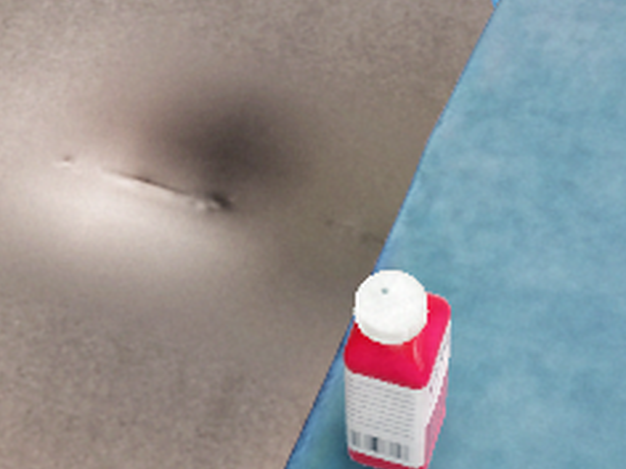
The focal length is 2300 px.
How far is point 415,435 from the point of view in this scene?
1.442 metres

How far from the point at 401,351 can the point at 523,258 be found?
0.240 m

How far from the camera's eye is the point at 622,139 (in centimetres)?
163.3

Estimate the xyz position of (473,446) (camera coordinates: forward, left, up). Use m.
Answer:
(1.517, -0.104, -0.138)

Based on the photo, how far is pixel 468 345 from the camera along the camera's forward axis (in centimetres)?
155.4

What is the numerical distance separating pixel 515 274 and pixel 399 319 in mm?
240

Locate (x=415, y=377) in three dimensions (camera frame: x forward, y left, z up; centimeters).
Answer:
(137.6, -6.0, -8.5)

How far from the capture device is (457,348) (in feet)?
5.095

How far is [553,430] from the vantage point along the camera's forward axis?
4.990ft

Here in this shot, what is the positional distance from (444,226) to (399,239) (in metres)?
0.033

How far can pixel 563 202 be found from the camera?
1.608 metres

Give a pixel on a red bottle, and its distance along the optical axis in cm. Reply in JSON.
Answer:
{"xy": [377, 393], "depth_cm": 140.6}

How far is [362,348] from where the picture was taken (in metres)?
1.377

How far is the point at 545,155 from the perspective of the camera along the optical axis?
1.628 metres
